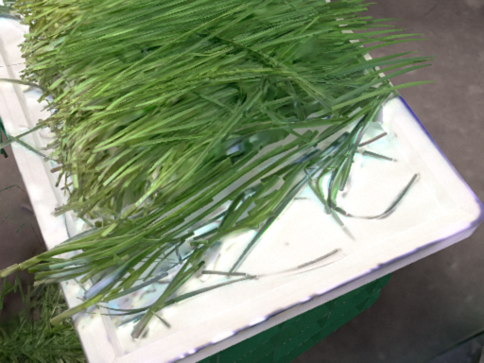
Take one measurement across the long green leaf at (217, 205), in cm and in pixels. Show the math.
True span ~ 40.3 cm
Opposite edges: (84, 295), (368, 105)
Apparent span = sqrt((368 - 84)**2 + (295 - 105)**2) = 342 px
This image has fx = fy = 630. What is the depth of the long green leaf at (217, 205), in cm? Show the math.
Depth = focal length * true span / apparent span = 630 * 40.3 / 342 = 74.2 cm
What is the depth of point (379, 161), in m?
0.759
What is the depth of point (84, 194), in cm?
68.9
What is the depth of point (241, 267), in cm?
68.0
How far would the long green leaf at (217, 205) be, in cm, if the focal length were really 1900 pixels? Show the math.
Depth = focal length * true span / apparent span = 1900 * 40.3 / 342 = 223.9 cm
